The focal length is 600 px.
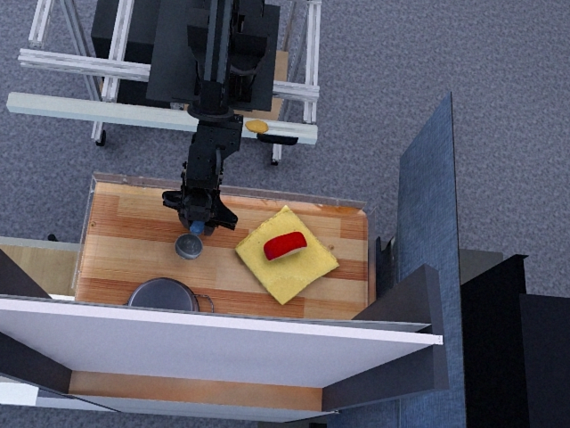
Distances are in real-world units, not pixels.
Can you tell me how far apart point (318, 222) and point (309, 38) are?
33.3 cm

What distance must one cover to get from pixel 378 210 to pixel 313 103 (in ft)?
2.13

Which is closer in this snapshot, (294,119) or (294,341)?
(294,341)

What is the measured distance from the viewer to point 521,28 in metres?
1.84

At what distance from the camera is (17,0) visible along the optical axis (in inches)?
64.31

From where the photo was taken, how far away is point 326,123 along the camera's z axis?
1633mm

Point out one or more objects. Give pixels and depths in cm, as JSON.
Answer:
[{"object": "red toy food", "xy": [289, 244], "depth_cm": 82.4}, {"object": "yellow folded cloth", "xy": [300, 267], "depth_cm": 85.0}, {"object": "blue-handled utensil", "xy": [186, 248], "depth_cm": 81.7}]

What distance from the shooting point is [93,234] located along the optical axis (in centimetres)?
83.2

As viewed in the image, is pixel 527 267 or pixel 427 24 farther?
pixel 427 24

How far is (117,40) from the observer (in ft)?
3.17

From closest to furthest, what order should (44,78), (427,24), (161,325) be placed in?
(161,325)
(44,78)
(427,24)

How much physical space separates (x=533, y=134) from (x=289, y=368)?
1361mm

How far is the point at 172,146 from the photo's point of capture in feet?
5.08

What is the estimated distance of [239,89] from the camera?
0.88m

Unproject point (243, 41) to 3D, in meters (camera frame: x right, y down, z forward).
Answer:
(-0.056, -0.233, 0.814)

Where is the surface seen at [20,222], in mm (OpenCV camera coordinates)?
(-626, 20, 1427)

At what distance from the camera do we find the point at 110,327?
0.43 metres

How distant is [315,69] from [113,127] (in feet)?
2.42
